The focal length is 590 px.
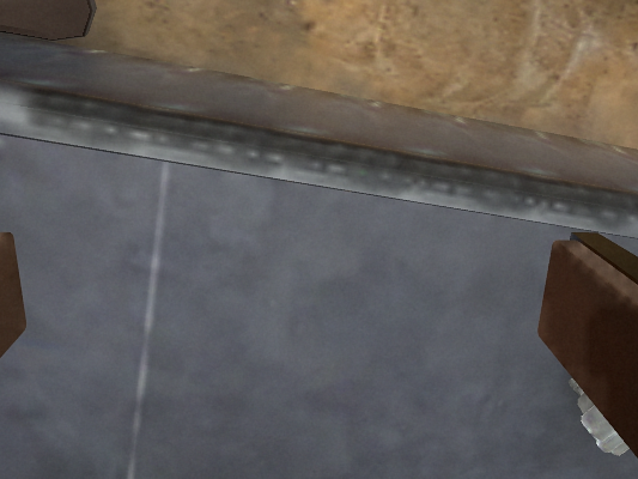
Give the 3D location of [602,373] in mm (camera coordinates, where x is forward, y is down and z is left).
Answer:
(70, 16, -33)

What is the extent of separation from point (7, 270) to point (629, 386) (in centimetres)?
7.7

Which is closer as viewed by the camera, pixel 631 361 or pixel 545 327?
pixel 631 361

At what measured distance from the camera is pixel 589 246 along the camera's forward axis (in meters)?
0.08

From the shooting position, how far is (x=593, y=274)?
7.3cm

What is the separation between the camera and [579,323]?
0.08 m

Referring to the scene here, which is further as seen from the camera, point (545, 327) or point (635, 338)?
point (545, 327)

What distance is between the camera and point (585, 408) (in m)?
0.29

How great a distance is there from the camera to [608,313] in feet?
0.23

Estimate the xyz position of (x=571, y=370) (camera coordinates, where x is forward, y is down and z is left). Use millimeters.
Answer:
(78, 17, -33)

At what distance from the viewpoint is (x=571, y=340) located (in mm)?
78

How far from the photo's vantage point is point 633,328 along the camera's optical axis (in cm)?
6.4

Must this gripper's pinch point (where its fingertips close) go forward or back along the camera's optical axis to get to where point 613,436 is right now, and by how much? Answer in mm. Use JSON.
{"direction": "forward", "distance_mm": 199}

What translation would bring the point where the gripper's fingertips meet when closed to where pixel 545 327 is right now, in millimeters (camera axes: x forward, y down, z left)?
(1, 6, -37)

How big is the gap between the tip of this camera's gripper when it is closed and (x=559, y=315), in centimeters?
3.8

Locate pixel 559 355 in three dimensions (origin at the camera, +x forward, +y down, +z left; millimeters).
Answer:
(81, 16, -32)

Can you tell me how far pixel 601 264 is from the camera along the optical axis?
7.5cm

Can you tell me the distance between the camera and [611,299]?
0.07m
